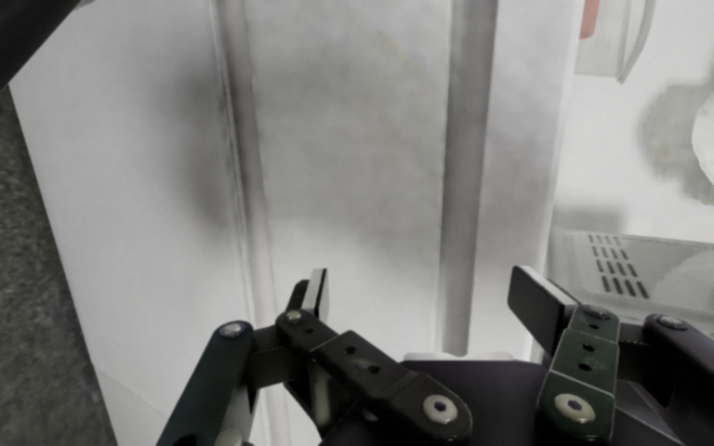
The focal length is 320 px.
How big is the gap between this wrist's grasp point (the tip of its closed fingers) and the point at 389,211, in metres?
0.071

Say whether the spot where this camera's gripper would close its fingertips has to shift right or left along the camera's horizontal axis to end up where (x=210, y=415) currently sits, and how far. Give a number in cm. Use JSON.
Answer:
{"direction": "left", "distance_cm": 6.1}

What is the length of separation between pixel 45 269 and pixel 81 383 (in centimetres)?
29.4

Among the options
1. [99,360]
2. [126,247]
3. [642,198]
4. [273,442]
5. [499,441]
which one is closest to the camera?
[499,441]

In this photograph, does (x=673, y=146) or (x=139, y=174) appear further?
(x=673, y=146)

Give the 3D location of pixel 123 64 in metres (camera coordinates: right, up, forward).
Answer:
(-0.253, 0.171, 0.345)

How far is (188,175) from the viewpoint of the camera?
1.102ft

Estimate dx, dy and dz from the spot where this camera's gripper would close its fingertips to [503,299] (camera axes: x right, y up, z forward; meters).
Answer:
(0.062, -0.022, 0.035)

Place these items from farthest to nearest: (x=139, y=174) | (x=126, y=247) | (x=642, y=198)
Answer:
(x=642, y=198) → (x=126, y=247) → (x=139, y=174)

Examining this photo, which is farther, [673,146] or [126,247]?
[673,146]

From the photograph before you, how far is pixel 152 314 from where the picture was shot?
1.519 ft

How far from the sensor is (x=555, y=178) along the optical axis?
17.0cm

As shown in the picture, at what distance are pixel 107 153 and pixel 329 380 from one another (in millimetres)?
470

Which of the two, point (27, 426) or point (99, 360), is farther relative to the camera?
point (27, 426)

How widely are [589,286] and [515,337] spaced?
0.669 ft

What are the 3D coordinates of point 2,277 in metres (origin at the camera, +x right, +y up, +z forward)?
(-0.695, -0.107, 0.624)

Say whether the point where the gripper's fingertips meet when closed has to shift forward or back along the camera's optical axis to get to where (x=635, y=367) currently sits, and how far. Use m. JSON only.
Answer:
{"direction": "back", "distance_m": 0.064}

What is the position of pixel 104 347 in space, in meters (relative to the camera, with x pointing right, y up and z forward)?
(-0.478, -0.237, 0.603)

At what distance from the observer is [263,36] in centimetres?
24.0

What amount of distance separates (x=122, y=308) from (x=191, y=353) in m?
0.179

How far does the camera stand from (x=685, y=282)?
1.107 feet

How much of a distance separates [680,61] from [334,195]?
67.1 centimetres

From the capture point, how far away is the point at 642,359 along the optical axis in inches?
3.83

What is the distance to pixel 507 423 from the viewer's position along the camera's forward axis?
0.067m

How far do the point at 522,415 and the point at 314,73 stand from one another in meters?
0.226

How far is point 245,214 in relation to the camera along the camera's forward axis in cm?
33.3

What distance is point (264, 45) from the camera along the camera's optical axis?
24.1 cm
